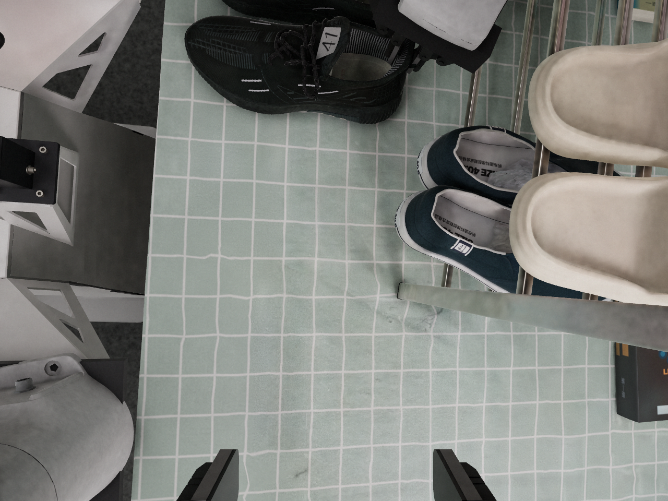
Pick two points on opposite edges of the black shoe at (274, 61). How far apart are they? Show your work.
True size ≈ 25.4 cm
Edges: (186, 53), (406, 75)
Size in pixels = √((406 - 186)² + (75 - 53)²) = 221 px
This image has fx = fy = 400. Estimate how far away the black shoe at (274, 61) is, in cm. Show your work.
Depth = focal length · true size / size in pixels = 400 · 25.4 / 221 = 46.0 cm
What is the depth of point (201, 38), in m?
0.452
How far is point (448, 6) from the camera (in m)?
0.265
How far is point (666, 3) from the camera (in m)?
0.357
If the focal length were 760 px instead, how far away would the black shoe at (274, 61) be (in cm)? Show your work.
Depth = focal length · true size / size in pixels = 760 · 25.4 / 221 = 87.3 cm
